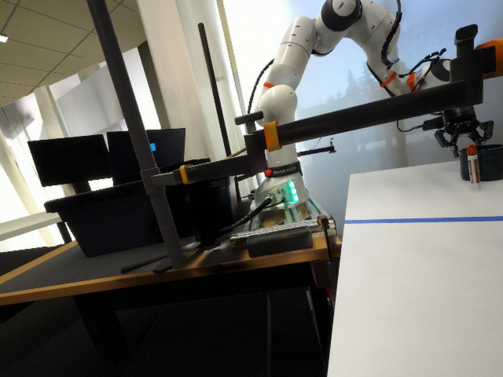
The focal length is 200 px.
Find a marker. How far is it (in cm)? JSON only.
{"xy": [474, 166], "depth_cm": 53.0}
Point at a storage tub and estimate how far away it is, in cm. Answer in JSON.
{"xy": [108, 220], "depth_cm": 68.7}
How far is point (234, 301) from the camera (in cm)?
108.1
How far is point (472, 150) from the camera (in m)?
0.524
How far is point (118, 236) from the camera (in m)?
0.706
